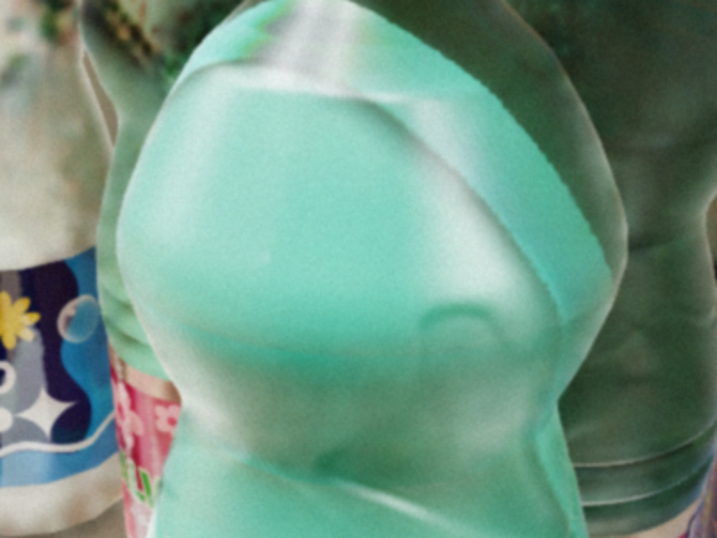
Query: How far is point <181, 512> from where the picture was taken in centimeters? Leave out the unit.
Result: 17.6
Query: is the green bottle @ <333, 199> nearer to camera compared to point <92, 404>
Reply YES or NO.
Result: YES
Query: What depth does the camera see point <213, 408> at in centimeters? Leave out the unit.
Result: 15.8
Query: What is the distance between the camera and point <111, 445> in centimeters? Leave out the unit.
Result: 42.2
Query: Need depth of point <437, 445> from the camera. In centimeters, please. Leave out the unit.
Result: 15.4
